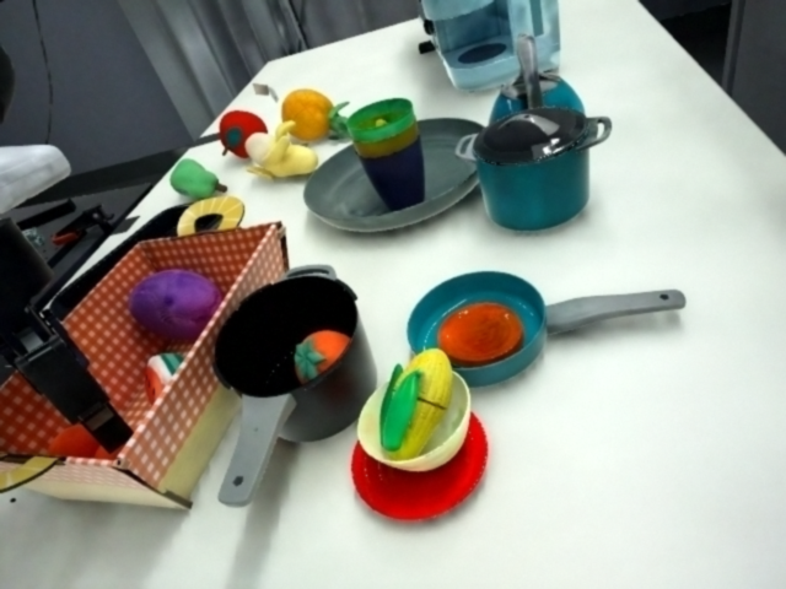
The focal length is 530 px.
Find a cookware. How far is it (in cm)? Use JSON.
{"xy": [510, 133], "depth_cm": 52.1}
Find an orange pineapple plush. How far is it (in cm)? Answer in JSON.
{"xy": [306, 112], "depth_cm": 87.3}
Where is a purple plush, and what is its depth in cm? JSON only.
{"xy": [162, 309], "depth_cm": 50.4}
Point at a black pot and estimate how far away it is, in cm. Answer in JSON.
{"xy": [328, 399], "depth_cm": 38.0}
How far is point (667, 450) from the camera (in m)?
0.331
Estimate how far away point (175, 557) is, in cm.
37.5
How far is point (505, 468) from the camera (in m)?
0.354
